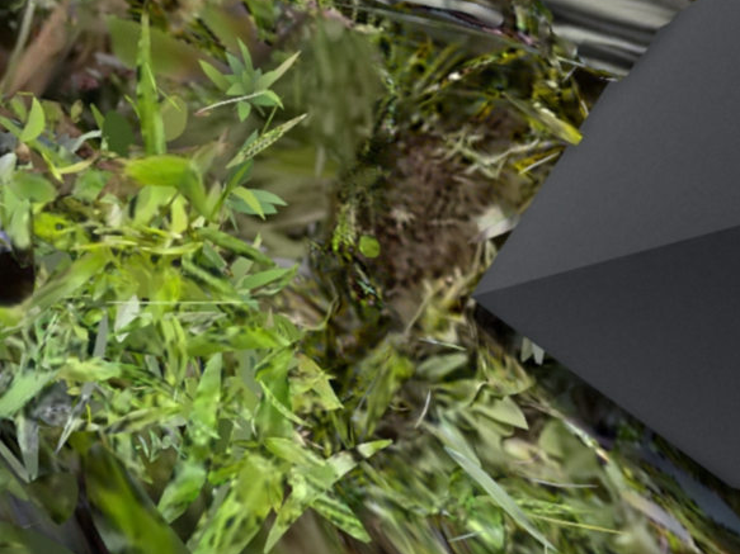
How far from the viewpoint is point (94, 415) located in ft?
1.097

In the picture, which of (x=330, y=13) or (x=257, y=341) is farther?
(x=330, y=13)

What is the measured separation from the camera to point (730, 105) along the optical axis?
0.940 feet

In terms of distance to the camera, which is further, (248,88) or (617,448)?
(617,448)

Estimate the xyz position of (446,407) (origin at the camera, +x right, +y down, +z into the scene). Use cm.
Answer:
(3.2, 5.5, 40.4)

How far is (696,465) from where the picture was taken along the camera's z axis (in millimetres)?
424

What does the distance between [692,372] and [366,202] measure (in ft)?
0.491

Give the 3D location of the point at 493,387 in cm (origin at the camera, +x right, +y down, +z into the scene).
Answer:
(5.1, 4.6, 40.5)

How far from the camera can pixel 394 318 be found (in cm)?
40.1

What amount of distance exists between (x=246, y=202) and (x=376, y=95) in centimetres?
8.2

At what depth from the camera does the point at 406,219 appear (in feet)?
1.346

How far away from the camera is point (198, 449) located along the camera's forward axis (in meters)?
0.333

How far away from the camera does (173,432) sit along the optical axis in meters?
0.345

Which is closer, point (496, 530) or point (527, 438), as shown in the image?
point (496, 530)

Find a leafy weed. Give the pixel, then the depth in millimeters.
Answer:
[13,292], 303 millimeters

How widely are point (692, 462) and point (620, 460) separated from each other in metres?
0.035

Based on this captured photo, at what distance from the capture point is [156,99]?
0.307 m

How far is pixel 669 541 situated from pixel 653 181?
172 mm
